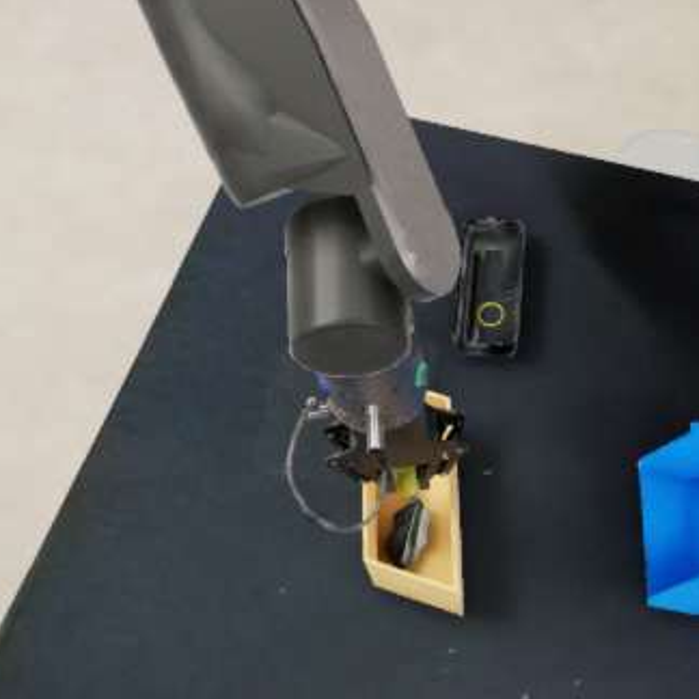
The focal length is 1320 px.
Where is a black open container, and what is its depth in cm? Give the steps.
Location: (492, 247)
Edge pixels: (457, 285), (521, 289)
Apparent size = sqrt((521 - 457)**2 + (289 - 285)**2) = 64 px
Real size ~ 4.9 cm
Distance = focal length * real size / apparent size = 1320 * 4.9 / 64 = 101.1 cm
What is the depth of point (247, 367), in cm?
100.7
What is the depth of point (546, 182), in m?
1.05
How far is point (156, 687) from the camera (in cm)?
90.6
